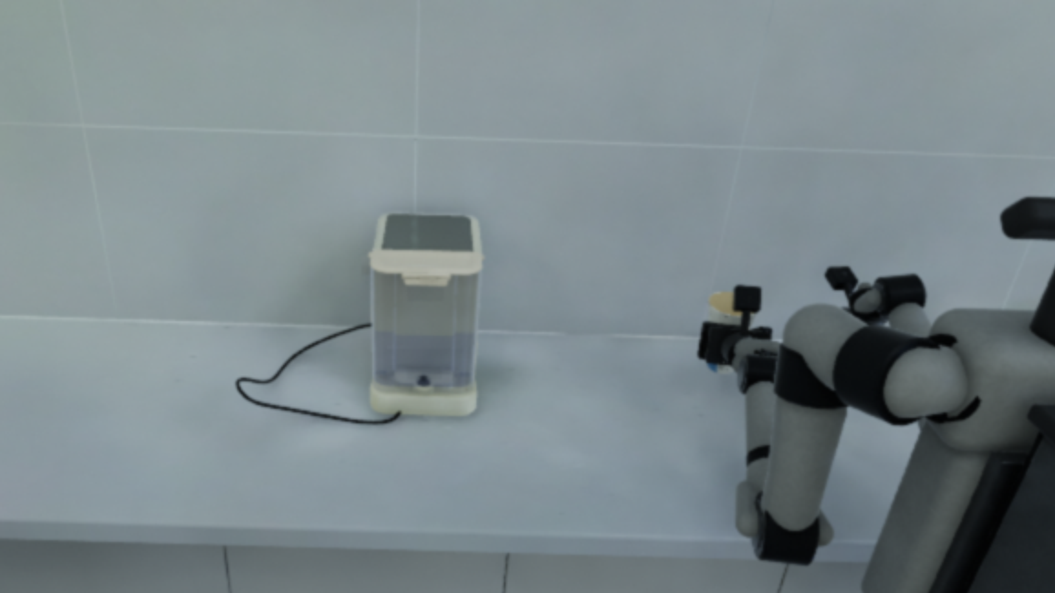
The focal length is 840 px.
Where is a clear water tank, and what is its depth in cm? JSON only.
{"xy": [431, 296], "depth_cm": 136.9}
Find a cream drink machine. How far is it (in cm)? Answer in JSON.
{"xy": [389, 234], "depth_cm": 146.2}
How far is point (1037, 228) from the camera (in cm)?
79.4
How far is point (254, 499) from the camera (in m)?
1.280
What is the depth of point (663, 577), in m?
1.361
